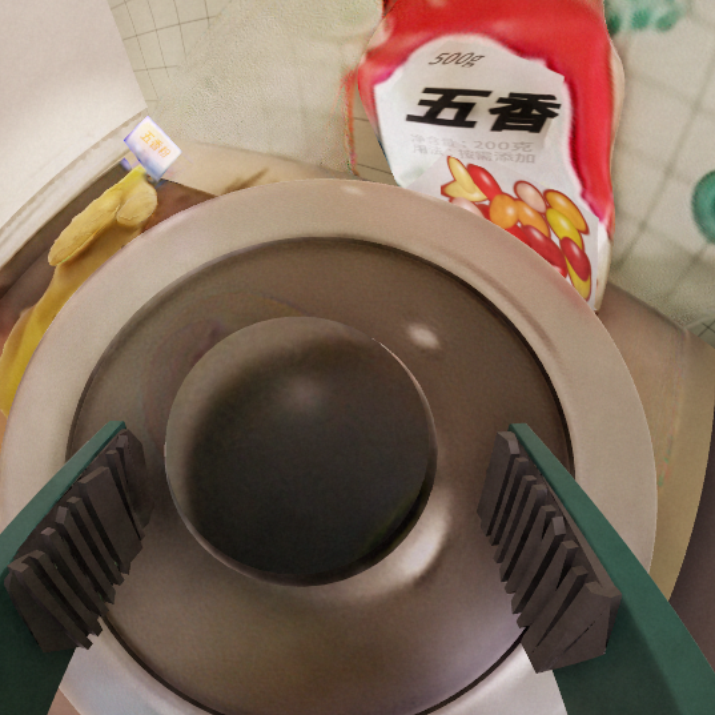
What left-right and up-down translation of the end effector aligns it with the small white sachet at (x=157, y=156), leaving depth alone? [m] Digits only. Count right and down as positive. (-0.165, -0.122)
gripper has to go left to reach point (x=91, y=342)? Return a boolean. true
how far to point (x=438, y=338) from gripper tips in each direction
[m] Digits only. Use signs: + is right and down and forward. (+0.036, -0.016, +0.045)
Suppose you drive the end effector forward by 0.12m. Would you still come up short of the small white sachet at (x=157, y=156)? Return a boolean. true
How much higher or lower than the tool line is point (x=241, y=304), as seen by the wrist camera? [m] Digits only. Positive means down. -0.025
